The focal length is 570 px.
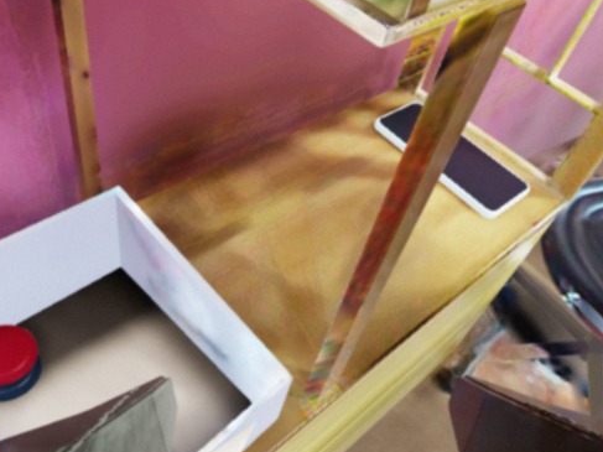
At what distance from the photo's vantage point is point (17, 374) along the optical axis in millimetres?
360

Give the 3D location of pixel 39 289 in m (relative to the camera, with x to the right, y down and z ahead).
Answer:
(-0.187, 0.046, 0.394)

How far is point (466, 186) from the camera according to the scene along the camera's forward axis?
602 millimetres

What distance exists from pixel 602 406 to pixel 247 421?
69.1 centimetres

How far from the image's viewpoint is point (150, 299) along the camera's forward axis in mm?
435

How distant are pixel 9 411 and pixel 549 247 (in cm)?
64.3

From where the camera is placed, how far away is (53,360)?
0.38m

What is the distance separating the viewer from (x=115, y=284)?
43.9 cm

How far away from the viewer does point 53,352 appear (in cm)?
38.9

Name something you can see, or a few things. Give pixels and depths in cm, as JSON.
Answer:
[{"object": "black phone", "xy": [495, 181], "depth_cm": 61.8}]

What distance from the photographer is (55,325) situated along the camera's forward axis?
0.40 meters

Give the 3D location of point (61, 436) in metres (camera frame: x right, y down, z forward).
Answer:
(-0.034, 0.030, 0.076)

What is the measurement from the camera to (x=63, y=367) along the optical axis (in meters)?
0.38
